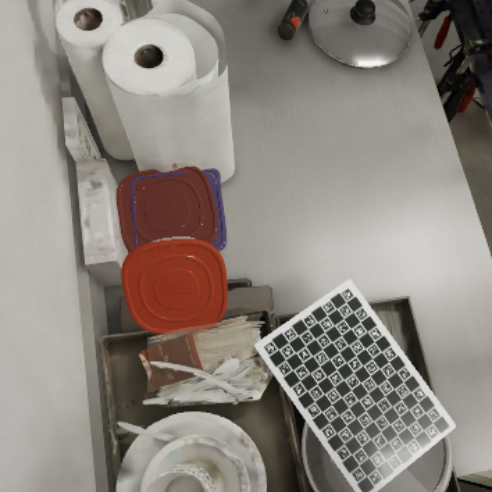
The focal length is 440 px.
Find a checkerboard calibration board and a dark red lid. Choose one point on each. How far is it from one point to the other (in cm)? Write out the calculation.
Checkerboard calibration board: pixel (363, 381), depth ≈ 72.2 cm
Dark red lid: pixel (181, 217), depth ≈ 78.2 cm
Difference in the image plane ≈ 41.7 cm
Depth difference = 78.2 − 72.2 = 6.0 cm
Distance = √(difference in the image plane² + depth difference²) = √(41.7² + 6.0²) = 42.1 cm
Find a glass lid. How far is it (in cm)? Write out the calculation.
Position in the image: (364, 31)
Opposite edges: (307, 25), (411, 25)
Apparent size = 411 − 307 = 104 px
True size ≈ 24.6 cm
Distance = focal length × true size ÷ apparent size = 440 × 24.6 ÷ 104 = 104.1 cm
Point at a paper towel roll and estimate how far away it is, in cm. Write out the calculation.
Position in the image: (168, 113)
Opposite edges: (112, 95), (227, 87)
Apparent size = √((227 − 112)² + (95 − 87)²) = 115 px
True size ≈ 16.9 cm
Distance = focal length × true size ÷ apparent size = 440 × 16.9 ÷ 115 = 64.7 cm
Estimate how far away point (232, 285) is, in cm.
83.2
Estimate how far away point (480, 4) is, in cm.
101.9
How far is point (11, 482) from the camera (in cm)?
40.8
